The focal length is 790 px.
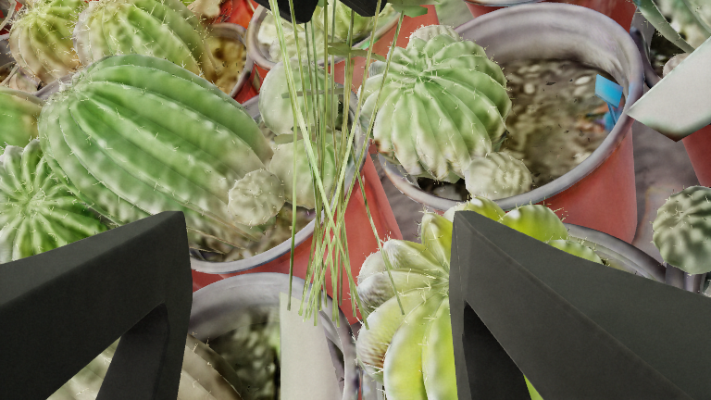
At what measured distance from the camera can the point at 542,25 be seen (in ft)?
1.21

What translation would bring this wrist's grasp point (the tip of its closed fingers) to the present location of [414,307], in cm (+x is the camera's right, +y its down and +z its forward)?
(2.2, 2.3, 10.9)

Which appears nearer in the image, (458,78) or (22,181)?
(458,78)

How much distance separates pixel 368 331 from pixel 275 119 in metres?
0.17

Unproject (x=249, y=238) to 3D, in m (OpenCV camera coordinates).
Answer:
(-0.051, 0.018, 0.379)

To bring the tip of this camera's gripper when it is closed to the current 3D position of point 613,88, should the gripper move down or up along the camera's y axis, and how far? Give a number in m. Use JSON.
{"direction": "up", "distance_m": 0.052}

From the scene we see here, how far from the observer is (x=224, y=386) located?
1.035 feet

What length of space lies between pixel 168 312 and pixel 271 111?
0.28 meters

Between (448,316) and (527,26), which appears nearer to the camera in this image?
(448,316)

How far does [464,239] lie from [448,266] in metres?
0.13

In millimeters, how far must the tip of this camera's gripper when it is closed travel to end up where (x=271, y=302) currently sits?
233

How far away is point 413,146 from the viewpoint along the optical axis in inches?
12.16

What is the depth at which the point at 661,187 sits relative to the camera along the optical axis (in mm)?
391

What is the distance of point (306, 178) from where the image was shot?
345 mm

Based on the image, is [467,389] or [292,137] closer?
[467,389]

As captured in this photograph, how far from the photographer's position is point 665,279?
0.877 ft

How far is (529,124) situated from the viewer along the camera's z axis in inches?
13.96

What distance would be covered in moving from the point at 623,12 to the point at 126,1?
0.27 metres

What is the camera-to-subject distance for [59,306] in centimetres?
6.7

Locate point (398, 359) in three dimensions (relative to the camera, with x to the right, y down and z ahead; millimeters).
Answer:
(12, 44, 219)

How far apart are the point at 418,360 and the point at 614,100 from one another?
5.97 inches

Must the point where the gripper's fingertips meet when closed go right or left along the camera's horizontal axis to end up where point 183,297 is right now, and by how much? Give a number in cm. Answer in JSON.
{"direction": "left", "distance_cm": 1.9}

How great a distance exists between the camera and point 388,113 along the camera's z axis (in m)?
0.31

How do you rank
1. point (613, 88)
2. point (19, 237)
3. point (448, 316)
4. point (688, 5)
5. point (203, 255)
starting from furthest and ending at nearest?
point (203, 255)
point (19, 237)
point (613, 88)
point (688, 5)
point (448, 316)

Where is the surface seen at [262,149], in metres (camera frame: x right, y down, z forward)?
(-0.044, -0.024, 0.371)

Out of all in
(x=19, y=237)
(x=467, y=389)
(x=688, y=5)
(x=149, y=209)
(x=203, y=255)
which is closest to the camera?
(x=467, y=389)

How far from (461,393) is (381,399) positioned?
0.19 meters
